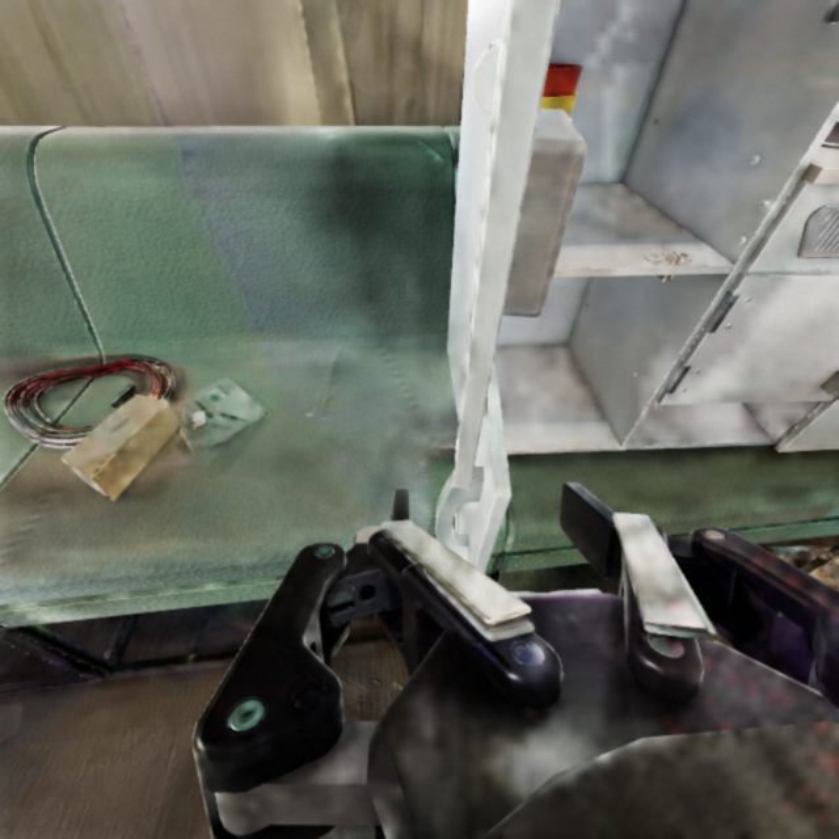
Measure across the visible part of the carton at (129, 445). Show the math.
Physical size: about 9.2 cm
Edges: (105, 421), (146, 462)
Size in the image = sqrt((146 - 105)^2 + (462 - 421)^2) = 58 px
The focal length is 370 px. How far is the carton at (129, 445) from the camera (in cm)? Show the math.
Distance from the camera = focal length * physical size / size in the image = 370 * 9.2 / 58 = 58.7 cm
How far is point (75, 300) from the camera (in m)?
0.739
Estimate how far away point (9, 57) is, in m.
0.675
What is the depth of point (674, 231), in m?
0.427
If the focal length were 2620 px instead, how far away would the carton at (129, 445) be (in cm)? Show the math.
Distance from the camera = focal length * physical size / size in the image = 2620 * 9.2 / 58 = 415.6 cm
